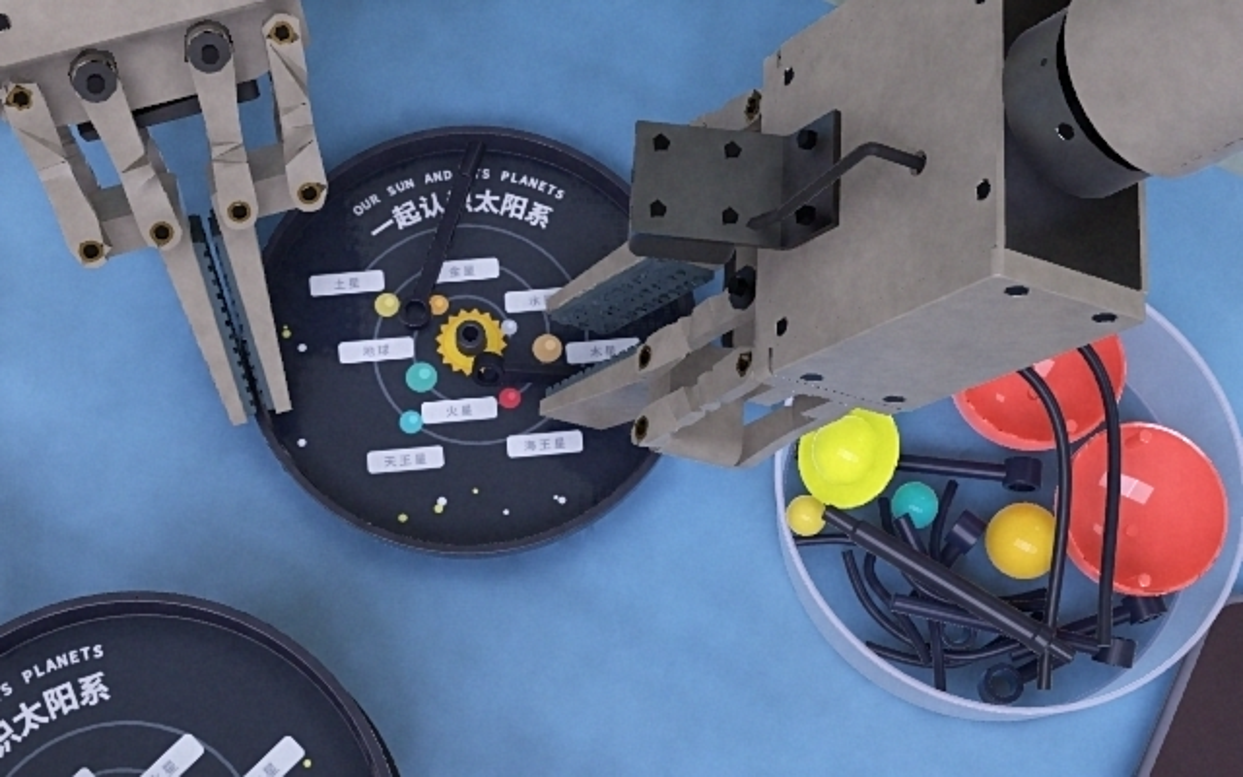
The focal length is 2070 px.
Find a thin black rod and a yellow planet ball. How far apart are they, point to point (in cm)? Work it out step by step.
Thin black rod: pixel (900, 616), depth ≈ 56.2 cm
Yellow planet ball: pixel (1022, 546), depth ≈ 55.6 cm
Difference across the image ≈ 3.7 cm
Depth difference = 56.2 - 55.6 = 0.6 cm
Total distance = √(difference across the image² + depth difference²) = √(3.7² + 0.6²) = 3.7 cm
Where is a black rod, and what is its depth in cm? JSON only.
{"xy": [494, 362], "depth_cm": 57.9}
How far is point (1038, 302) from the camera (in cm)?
40.6
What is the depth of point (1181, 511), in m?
0.571
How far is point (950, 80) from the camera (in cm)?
42.0
